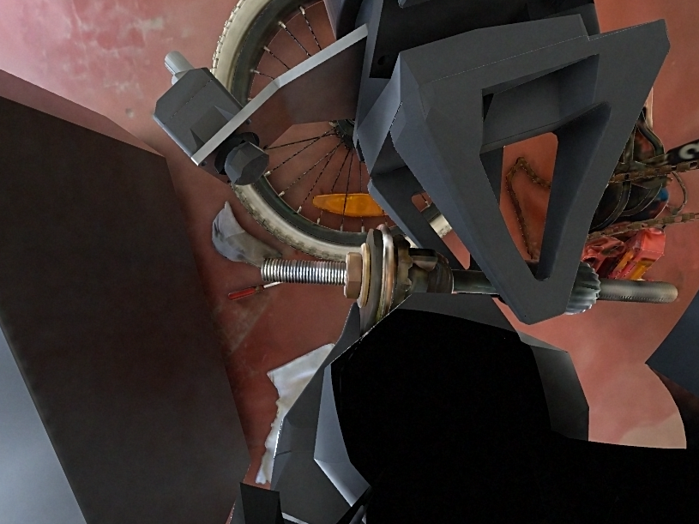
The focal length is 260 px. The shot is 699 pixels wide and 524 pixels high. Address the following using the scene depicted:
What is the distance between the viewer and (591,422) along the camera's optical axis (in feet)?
1.441

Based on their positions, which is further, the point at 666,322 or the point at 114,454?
the point at 666,322

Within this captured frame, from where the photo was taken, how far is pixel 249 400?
43.2 cm

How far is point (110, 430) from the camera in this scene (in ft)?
0.678

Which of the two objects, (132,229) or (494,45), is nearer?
(494,45)

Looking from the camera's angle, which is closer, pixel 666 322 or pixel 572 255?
pixel 572 255

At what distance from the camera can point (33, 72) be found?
0.364m

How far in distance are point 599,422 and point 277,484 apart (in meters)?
0.643

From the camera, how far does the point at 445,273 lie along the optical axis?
9.4 cm

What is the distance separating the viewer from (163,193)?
12.89 inches

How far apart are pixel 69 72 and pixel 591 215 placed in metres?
0.594

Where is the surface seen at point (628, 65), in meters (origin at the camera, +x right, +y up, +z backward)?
(0.068, 0.047, -0.065)

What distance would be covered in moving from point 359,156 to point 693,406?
0.152m

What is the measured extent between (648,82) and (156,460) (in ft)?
1.311

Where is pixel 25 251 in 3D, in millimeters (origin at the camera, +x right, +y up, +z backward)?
(-226, 6, -178)

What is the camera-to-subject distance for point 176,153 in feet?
1.240

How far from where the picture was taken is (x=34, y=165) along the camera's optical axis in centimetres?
19.5
